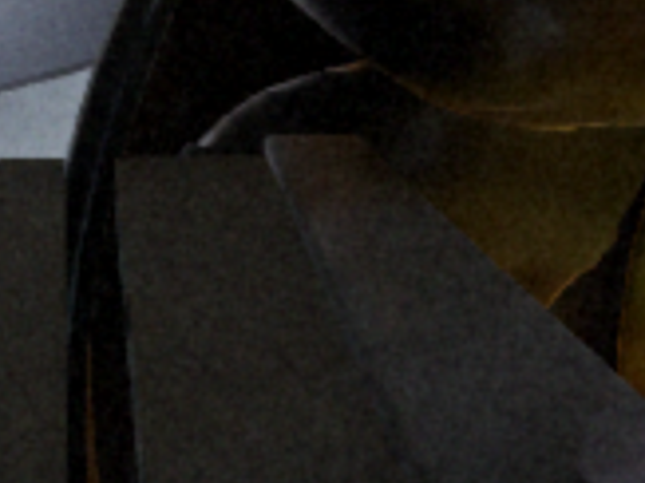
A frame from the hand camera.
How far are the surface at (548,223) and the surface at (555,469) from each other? Approximately 57 millimeters.
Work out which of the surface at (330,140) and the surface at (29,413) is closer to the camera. The surface at (29,413).
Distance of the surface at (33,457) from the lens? Approximately 67 millimeters.
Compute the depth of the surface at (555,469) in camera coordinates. Approximately 64 millimeters.
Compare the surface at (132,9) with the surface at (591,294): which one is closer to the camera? The surface at (132,9).
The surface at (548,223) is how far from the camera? Approximately 120 millimeters.
